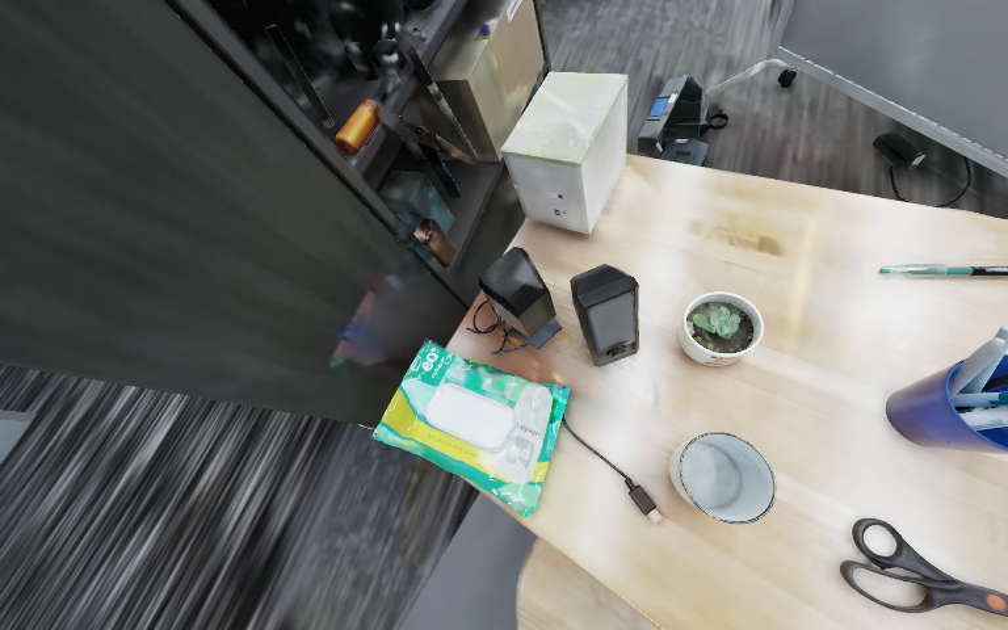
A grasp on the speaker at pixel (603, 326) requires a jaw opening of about 2.6 in.
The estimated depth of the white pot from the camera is 16.0 in.
